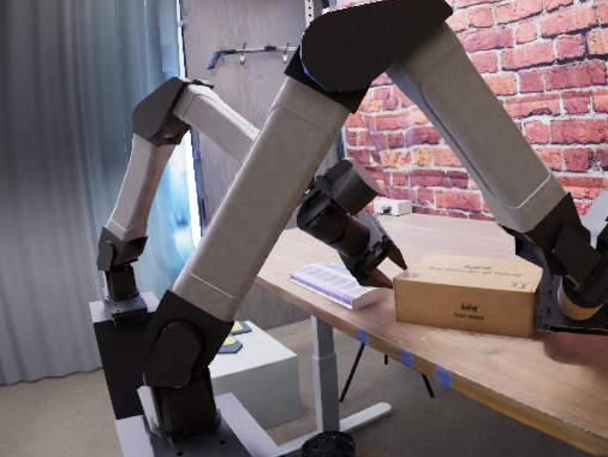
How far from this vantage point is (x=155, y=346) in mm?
349

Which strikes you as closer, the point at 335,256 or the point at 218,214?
the point at 218,214

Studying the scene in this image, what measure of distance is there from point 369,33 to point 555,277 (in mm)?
368

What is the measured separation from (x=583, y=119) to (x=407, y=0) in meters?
0.908

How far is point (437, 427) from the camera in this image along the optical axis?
5.460 ft

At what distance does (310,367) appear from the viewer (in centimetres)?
232.5

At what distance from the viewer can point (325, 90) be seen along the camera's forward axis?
326 millimetres

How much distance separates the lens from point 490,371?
0.480m

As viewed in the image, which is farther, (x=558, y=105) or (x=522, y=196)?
(x=558, y=105)

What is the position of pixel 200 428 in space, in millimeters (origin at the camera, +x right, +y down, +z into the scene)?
(-92, 188, 384)

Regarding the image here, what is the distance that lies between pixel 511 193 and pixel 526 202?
1.6 cm

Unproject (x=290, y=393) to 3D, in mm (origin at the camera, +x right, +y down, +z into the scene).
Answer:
(-46, 692, 1804)

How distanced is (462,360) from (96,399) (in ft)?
6.785

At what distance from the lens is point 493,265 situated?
0.653 meters

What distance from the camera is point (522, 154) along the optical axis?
346 millimetres

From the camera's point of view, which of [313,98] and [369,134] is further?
[369,134]

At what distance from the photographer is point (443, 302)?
1.997 ft

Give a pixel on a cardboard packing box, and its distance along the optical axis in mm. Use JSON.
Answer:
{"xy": [427, 296], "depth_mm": 624}
